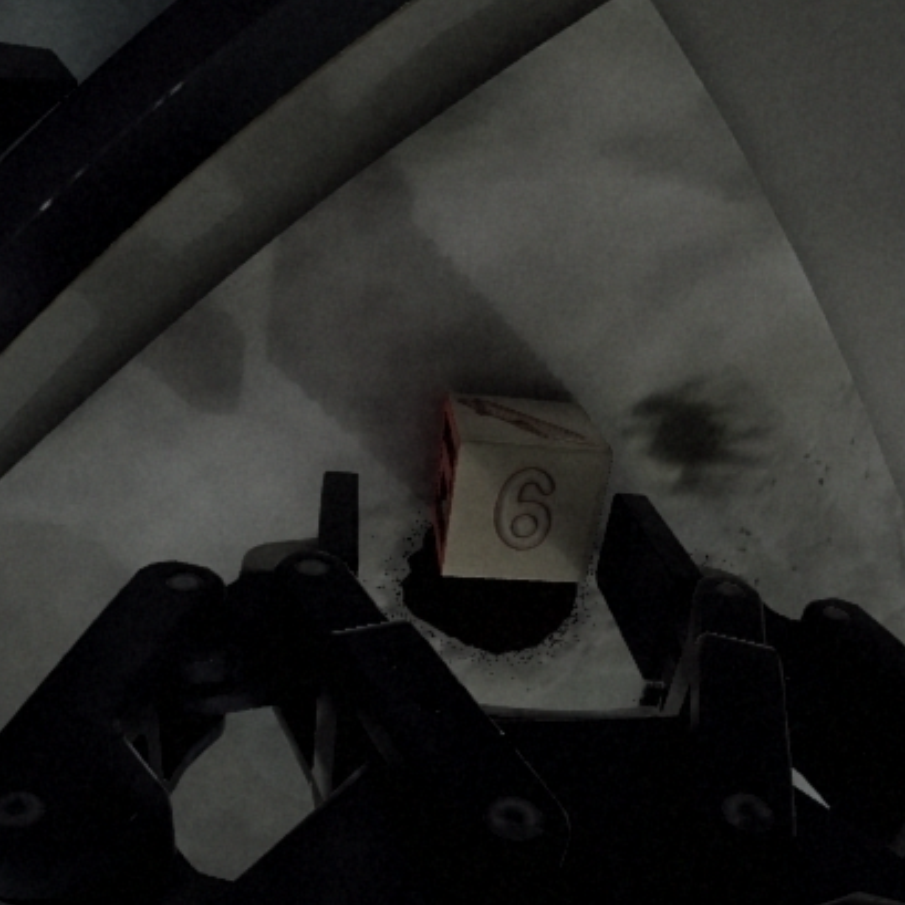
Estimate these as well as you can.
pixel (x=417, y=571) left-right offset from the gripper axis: 0.4 in to the left
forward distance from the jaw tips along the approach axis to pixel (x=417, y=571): 0.6 in
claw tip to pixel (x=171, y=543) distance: 2.9 in
